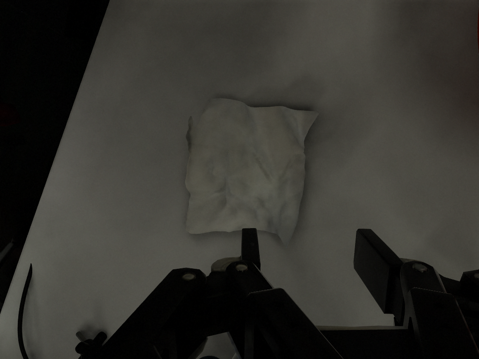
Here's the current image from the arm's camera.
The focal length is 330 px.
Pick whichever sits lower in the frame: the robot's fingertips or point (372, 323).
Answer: Point (372, 323)
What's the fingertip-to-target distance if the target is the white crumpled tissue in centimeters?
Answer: About 10.7 cm
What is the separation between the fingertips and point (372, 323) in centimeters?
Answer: About 13.5 cm
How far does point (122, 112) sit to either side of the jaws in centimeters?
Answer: 14.4 cm to the left
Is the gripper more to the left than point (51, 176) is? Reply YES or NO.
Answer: NO
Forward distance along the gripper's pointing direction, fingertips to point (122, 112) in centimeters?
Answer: About 16.8 cm
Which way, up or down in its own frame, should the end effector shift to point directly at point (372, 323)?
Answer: Down
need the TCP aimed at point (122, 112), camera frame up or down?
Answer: Up
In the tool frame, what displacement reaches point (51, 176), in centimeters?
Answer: 24.5 cm to the left, 1.6 cm down, 21.2 cm forward
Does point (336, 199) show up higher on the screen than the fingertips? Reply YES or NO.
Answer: YES
